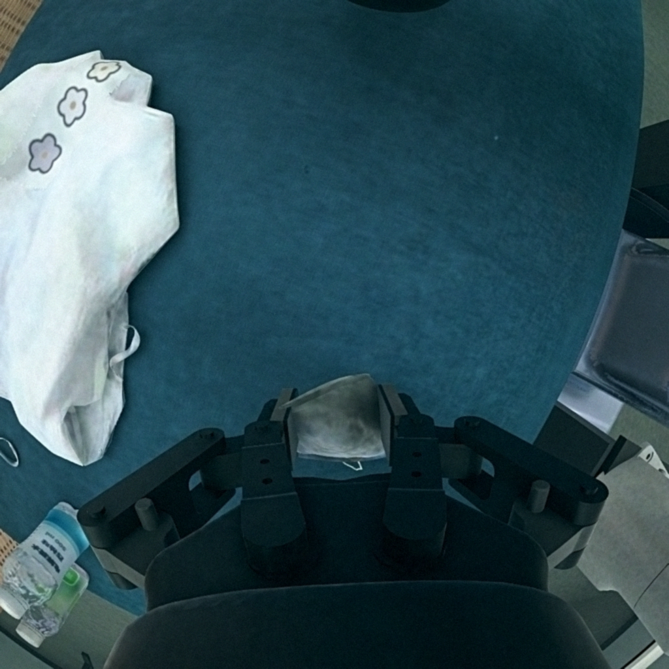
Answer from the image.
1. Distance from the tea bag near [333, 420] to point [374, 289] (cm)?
13.1 centimeters
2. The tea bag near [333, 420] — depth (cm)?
13.4 centimeters
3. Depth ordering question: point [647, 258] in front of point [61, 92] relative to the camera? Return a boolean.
false
